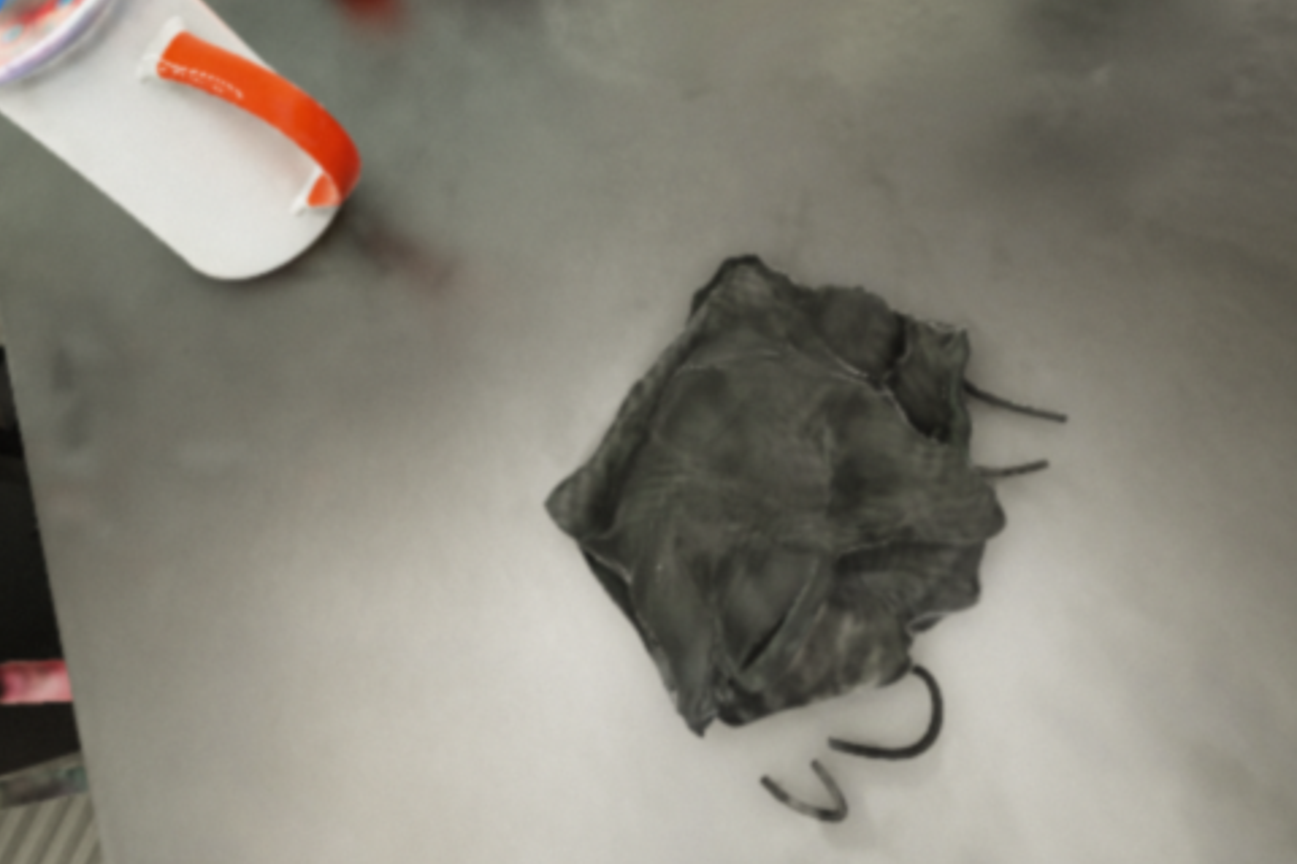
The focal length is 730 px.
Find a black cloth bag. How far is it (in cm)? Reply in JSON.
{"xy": [759, 534], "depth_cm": 19.9}
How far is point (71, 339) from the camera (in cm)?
33.5
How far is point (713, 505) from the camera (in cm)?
19.9
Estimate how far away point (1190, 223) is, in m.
0.232
